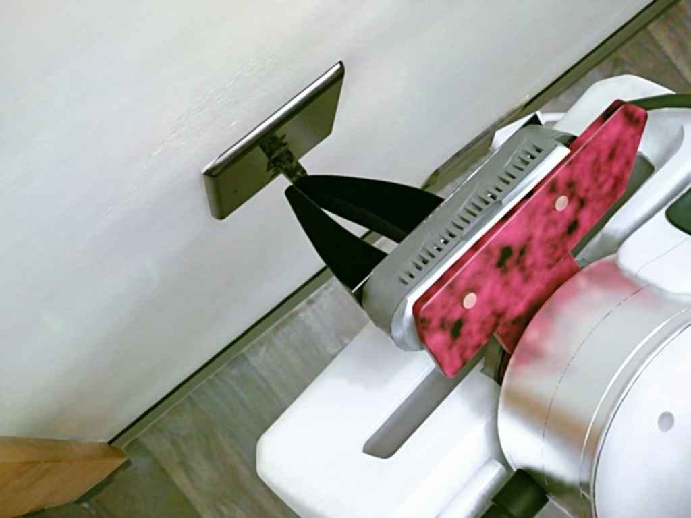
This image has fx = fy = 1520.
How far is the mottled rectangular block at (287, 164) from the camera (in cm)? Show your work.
Actual size ~ 1.4 cm
Opposite edges: (278, 154), (299, 179)
Apparent size = sqrt((299 - 278)**2 + (179 - 154)**2) = 33 px
Distance = focal length * actual size / apparent size = 1520 * 1.4 / 33 = 64.5 cm
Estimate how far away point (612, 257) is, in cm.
48.3
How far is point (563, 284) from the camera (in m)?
0.477
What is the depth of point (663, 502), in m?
0.432
